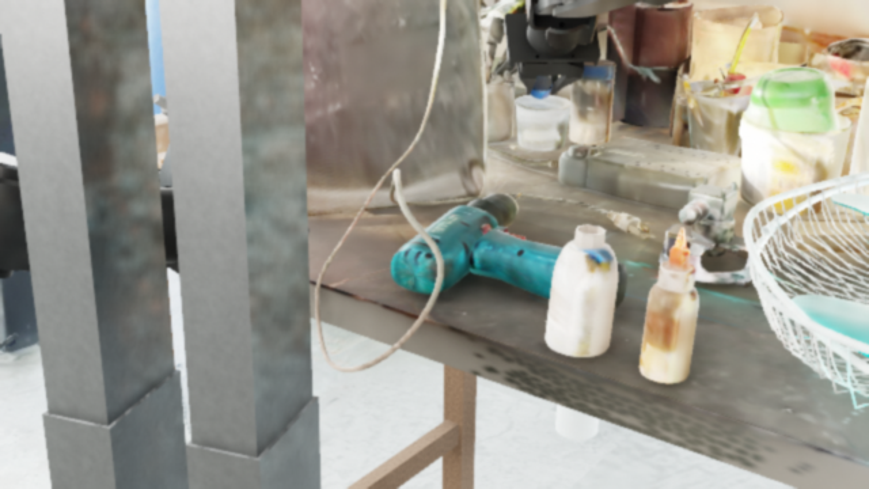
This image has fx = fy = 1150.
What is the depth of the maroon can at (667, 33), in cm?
148.5
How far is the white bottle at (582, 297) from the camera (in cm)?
85.6
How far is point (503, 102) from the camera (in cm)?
137.8
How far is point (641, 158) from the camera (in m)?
1.223
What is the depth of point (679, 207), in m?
1.170
